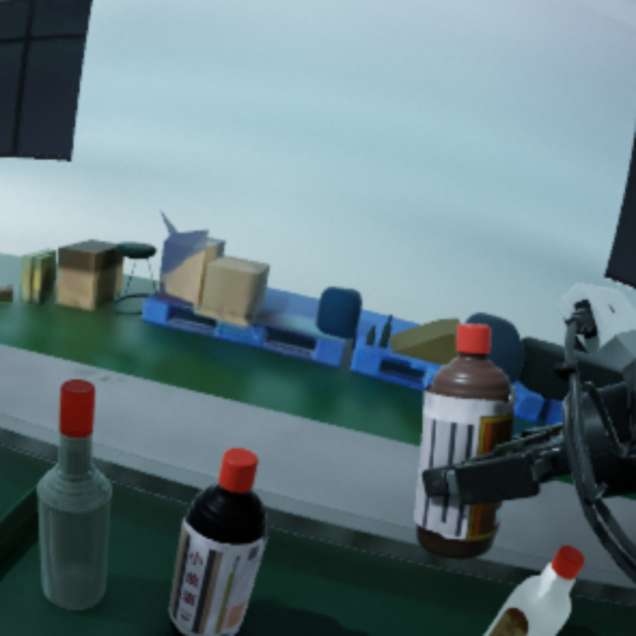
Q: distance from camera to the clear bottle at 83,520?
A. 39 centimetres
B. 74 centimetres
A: A.
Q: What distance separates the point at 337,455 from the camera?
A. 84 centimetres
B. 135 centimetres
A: A.
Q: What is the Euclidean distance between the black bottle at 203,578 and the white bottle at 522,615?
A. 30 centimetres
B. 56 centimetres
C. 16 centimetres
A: A.
